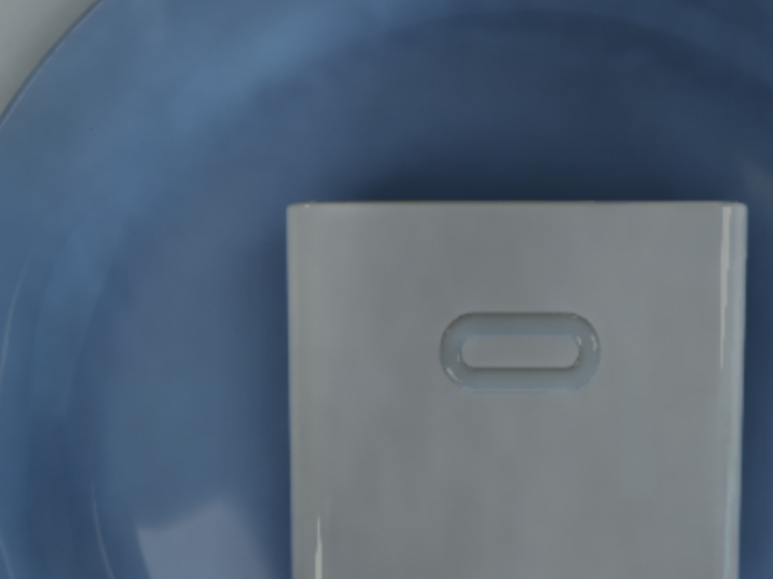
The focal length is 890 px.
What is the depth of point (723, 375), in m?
0.112
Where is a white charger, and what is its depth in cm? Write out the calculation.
Pixel: (475, 396)
Endpoints: (290, 479), (741, 479)
Size in the image = 741 - 290 = 451 px
Real size ≈ 5.7 cm
Distance = focal length * real size / size in the image = 890 * 5.7 / 451 = 11.2 cm
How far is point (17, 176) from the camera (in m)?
0.126
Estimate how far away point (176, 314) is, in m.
0.139
